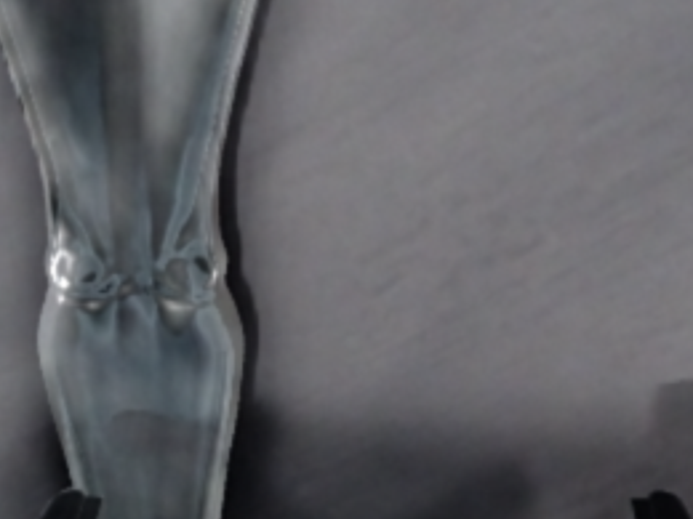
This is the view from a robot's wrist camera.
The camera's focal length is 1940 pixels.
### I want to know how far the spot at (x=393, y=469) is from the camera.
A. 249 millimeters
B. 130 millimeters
B

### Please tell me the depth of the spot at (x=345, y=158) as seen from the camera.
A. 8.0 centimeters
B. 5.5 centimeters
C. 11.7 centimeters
C

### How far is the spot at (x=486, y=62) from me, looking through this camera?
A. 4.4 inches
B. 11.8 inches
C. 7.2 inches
A

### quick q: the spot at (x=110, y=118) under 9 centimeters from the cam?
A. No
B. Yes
A

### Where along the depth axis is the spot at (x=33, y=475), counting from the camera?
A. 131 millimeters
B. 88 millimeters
A

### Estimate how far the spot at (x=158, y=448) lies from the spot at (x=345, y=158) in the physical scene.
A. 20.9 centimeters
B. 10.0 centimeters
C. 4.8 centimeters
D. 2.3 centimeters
D

